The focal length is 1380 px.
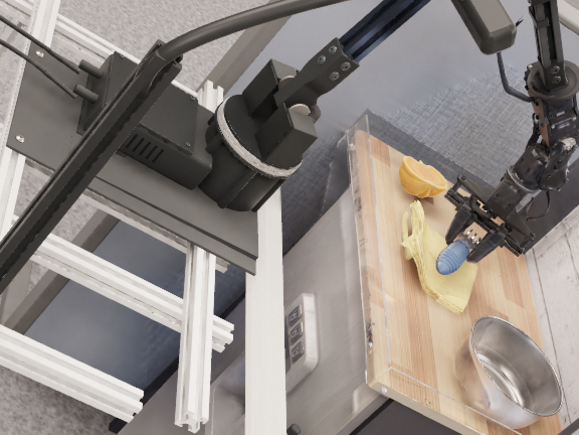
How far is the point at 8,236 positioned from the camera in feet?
3.315

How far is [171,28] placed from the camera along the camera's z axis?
272.2 centimetres

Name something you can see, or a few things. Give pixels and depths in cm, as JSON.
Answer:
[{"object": "metal bowl", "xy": [505, 359], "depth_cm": 142.2}, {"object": "fork", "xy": [446, 257], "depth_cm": 143.0}, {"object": "yellow napkin", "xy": [434, 285], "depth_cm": 144.1}, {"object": "orange toy food", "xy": [422, 177], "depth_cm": 152.9}]

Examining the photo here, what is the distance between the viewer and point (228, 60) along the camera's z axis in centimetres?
158.9

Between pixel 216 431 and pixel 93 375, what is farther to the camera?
pixel 216 431

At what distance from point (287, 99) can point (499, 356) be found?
372 mm

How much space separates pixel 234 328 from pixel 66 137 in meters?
0.502

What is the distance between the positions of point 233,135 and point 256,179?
4.9 cm

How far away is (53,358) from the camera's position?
1.073m

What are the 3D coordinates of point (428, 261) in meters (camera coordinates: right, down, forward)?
(0.148, 0.046, 1.464)

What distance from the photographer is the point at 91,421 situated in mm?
1891

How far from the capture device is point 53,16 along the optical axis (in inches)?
52.84

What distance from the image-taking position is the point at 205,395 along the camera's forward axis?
3.660 feet

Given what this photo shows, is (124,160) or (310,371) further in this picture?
(310,371)

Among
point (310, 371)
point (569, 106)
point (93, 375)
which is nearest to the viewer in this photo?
point (93, 375)

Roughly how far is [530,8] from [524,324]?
0.407 m

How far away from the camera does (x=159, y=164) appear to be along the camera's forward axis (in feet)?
4.136

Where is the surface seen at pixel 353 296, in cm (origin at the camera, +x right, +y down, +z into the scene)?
(6.7, 8.2, 144.2)
